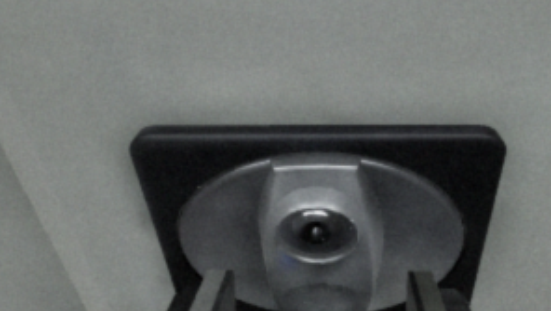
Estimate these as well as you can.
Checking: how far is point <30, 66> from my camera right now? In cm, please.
16.7 cm
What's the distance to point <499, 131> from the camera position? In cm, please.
17.3 cm
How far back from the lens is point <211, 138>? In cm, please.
17.4 cm
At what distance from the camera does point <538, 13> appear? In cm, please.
14.6 cm
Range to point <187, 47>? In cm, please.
16.0 cm
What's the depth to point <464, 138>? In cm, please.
16.9 cm
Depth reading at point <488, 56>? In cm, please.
15.6 cm
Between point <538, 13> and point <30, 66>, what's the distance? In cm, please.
10.5 cm
